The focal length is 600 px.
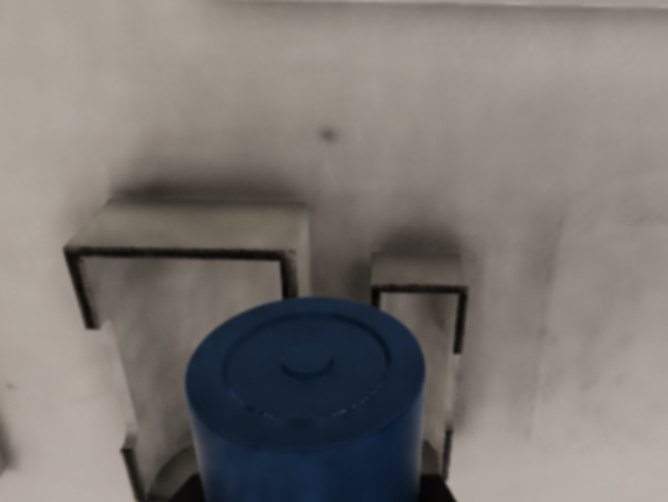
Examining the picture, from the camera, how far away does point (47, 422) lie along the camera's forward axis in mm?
156

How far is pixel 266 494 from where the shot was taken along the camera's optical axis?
0.236 feet

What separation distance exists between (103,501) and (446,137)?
0.136 meters

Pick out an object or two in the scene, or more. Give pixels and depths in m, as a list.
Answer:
- large blue cylinder (297, 467): 0.069 m

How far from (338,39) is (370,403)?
0.064m

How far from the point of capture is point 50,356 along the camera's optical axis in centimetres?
14.5

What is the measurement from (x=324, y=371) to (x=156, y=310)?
0.062m

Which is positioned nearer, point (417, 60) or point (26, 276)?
point (417, 60)

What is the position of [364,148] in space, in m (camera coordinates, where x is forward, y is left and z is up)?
(0.115, -0.006, 0.019)

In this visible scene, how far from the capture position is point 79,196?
12.5 cm

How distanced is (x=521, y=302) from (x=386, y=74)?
0.187ft

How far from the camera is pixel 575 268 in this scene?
124mm

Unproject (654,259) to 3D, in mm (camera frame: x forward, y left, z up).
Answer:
(122, -67, -2)

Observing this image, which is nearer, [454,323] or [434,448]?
[454,323]

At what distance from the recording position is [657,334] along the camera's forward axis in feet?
0.429

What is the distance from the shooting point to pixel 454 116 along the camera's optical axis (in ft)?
0.364

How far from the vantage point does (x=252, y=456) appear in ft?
0.227
